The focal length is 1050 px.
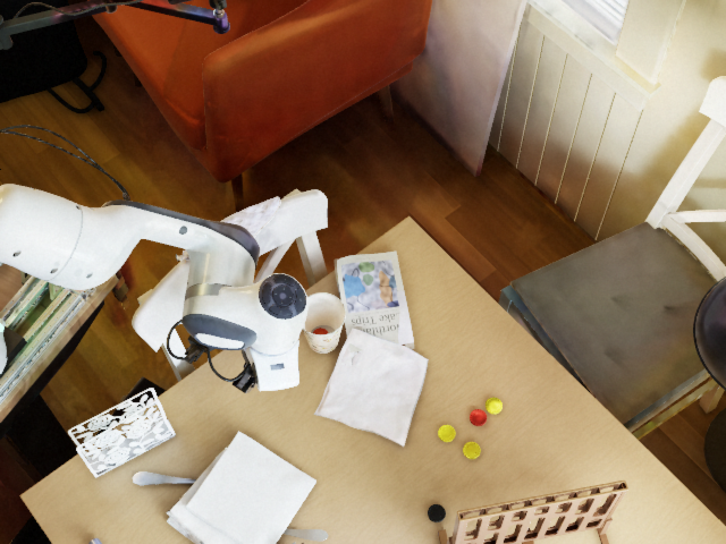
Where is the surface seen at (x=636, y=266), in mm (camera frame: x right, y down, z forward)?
(604, -11, 2309)

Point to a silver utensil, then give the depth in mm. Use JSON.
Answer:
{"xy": [150, 476], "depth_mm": 1840}

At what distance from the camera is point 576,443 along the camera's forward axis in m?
1.869

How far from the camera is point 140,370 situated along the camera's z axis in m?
2.757

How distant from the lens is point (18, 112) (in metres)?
3.183

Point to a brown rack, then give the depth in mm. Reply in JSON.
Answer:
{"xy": [587, 519], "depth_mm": 1683}

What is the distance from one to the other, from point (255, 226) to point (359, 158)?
48.82 inches

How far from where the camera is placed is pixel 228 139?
256.8cm

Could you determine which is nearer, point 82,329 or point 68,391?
point 82,329

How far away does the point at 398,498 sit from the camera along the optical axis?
1823 millimetres

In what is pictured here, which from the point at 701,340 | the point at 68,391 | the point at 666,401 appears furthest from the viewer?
the point at 68,391

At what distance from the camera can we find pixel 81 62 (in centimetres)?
322.8

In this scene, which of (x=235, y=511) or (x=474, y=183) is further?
(x=474, y=183)

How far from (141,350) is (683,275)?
1.395 m

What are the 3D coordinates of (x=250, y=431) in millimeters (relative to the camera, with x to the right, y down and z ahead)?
(-203, 287, 1886)

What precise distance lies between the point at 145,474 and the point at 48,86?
69.05 inches

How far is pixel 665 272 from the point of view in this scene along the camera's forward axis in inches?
90.68

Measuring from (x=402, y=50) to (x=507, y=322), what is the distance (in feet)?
3.399

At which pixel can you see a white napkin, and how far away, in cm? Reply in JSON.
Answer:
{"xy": [359, 393], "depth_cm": 191.4}

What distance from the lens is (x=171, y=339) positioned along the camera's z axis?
192.5 cm
